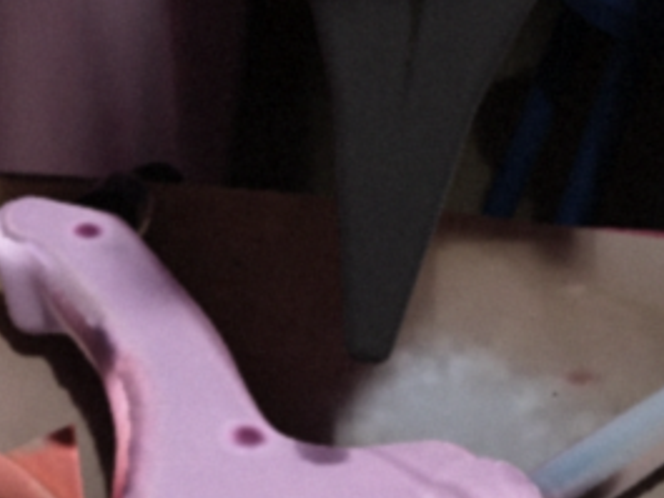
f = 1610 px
1. I need to know: is the white glue stick at (655, 439) over 300 mm from the camera? Answer in JSON.
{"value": false}
2. How much farther into the scene does the surface at (607, 203) lie than the surface at (26, 339)? (Unit: millimetres) Answer in JSON.
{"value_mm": 1501}
3. Give the depth of the surface at (627, 96) relative to the camera. (Unit: millimetres) Answer in JSON.
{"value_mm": 1177}
4. Say the depth of the surface at (196, 266). (Unit: millimetres) Answer in JSON.
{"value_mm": 304}
5. Compute the depth of the surface at (319, 361) in camera coordinates. (Unit: millimetres) Answer in JSON.
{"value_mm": 283}
